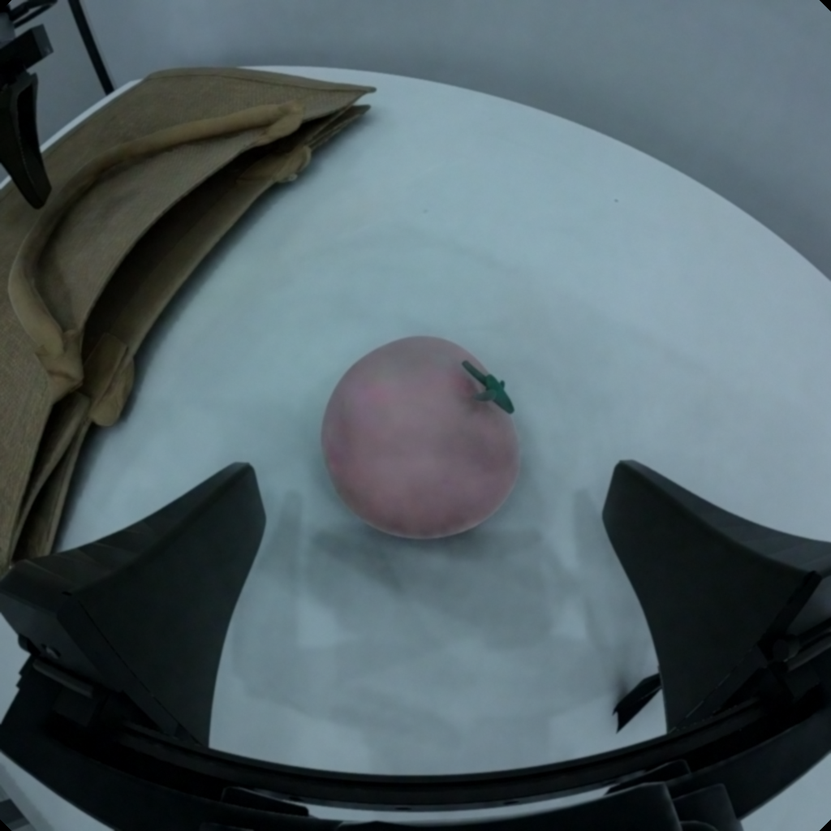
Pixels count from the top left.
To touch pixel (807, 355), the robot must shift its gripper 25.7 cm right, 2.9 cm up and 8.6 cm forward.
The left/right gap between the gripper fingers and pixel (81, 406) measures 15.3 cm left.
The Euclidean distance from the gripper fingertips to pixel (429, 225) is 15.5 cm.
